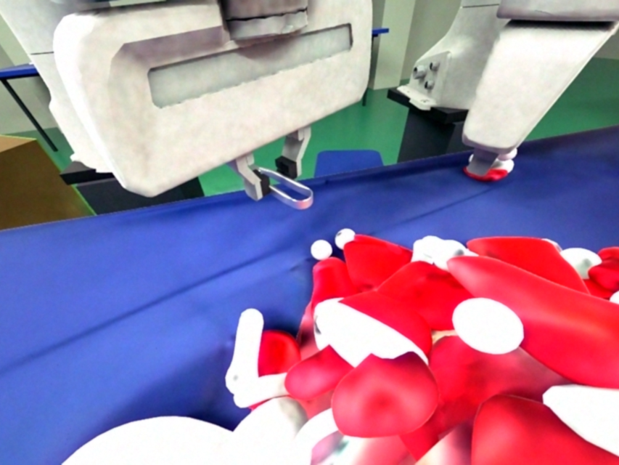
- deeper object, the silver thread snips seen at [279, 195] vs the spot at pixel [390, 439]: silver thread snips seen at [279, 195]
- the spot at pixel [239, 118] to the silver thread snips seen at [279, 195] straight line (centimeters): 7
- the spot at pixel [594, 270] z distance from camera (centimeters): 12
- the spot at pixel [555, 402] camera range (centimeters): 7
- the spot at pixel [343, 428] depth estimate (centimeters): 8
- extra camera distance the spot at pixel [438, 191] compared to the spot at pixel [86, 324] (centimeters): 12
